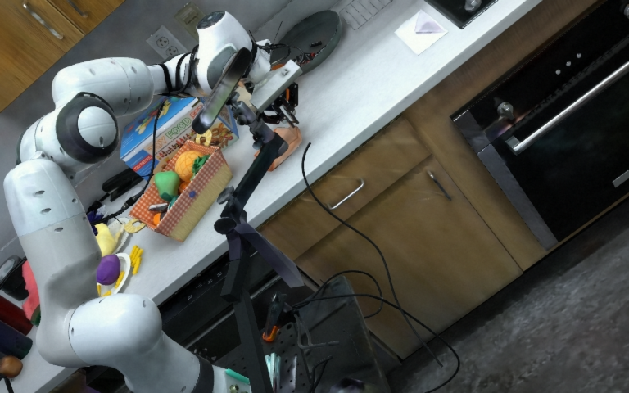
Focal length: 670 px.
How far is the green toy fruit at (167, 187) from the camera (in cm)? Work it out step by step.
Actual span ≈ 8.0 cm
Endpoints: (167, 171), (167, 201)
Span in pixels = 201 − 171 = 30 px
Depth = focal length × actual span ÷ span in pixels = 670 × 8.0 ÷ 30 = 178.7 cm
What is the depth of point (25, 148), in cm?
113.4
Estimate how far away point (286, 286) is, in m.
1.73
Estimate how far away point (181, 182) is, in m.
1.86
